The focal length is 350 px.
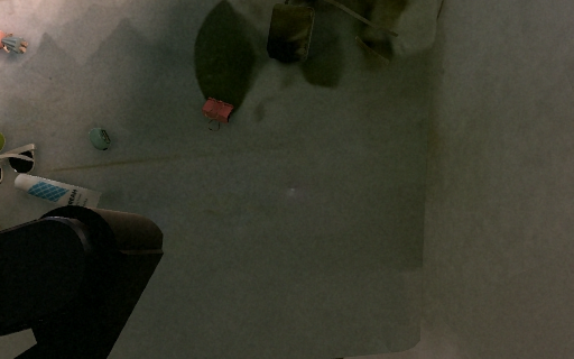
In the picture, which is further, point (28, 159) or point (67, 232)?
point (28, 159)

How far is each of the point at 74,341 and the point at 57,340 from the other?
1.5 cm

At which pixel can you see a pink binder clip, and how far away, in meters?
[213, 109], 0.545 meters

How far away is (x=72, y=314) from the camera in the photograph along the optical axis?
11.54 inches

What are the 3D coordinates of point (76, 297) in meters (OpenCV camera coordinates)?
(-0.164, 0.092, 0.276)

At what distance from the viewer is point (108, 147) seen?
555mm

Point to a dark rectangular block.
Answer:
(290, 20)

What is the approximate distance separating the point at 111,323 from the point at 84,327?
1.41 inches

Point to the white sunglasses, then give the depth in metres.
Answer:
(27, 157), 0.546 metres

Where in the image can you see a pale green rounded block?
(99, 134)

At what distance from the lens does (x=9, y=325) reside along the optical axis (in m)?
0.279

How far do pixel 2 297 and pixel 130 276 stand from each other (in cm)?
9.4

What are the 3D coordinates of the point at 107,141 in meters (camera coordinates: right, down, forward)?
(-0.278, -0.058, 0.547)

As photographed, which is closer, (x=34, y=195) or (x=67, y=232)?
(x=67, y=232)

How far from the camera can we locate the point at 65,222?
287 mm

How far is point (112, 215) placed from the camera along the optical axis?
12.72 inches

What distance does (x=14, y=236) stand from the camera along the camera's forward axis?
29.2 centimetres

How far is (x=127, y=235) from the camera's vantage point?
31.8 centimetres

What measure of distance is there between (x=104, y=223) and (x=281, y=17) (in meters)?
0.380

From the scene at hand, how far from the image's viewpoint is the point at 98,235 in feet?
0.991

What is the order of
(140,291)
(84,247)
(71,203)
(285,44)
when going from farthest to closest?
(71,203), (285,44), (140,291), (84,247)
